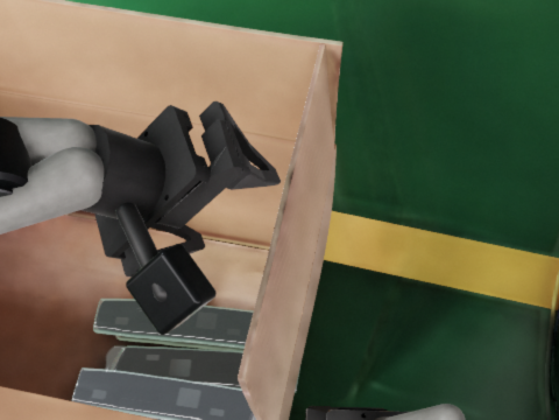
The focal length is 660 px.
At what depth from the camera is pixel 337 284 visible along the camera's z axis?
1098mm

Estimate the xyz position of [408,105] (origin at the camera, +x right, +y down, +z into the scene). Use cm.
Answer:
(25.6, -20.7, 130.2)

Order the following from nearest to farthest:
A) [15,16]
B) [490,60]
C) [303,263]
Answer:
[303,263] → [15,16] → [490,60]

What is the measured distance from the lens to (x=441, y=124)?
1278 millimetres

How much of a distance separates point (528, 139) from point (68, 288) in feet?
2.903

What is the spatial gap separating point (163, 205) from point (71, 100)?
498 mm

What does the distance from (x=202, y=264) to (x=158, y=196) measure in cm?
66.4

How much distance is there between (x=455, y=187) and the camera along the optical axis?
1.202 m

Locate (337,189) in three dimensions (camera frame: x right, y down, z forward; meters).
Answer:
(0.105, -0.037, 1.197)

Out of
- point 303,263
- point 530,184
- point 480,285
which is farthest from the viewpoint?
point 530,184

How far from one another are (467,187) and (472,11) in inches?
18.61

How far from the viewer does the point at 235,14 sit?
1432mm

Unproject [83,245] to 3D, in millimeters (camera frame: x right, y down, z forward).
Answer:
(-331, 60, 1112)

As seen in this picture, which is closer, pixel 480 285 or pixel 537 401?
pixel 537 401

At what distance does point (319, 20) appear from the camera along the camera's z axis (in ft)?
4.675

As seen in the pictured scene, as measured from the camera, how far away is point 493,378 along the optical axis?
3.335 ft

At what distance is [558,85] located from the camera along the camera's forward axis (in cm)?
133.3

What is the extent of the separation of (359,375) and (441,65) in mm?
685

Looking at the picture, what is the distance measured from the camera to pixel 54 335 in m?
1.029

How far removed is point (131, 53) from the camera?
75.6 cm

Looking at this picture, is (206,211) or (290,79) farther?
(206,211)

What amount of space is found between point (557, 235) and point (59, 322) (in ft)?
2.800

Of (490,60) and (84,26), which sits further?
(490,60)
